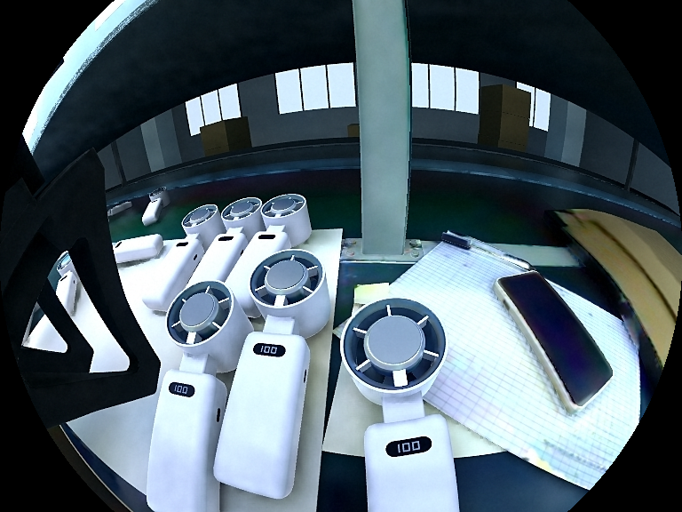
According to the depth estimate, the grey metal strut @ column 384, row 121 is eighteen centimetres from the camera.
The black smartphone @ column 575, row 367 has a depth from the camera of ten centimetres.
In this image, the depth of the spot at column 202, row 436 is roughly eight centimetres.
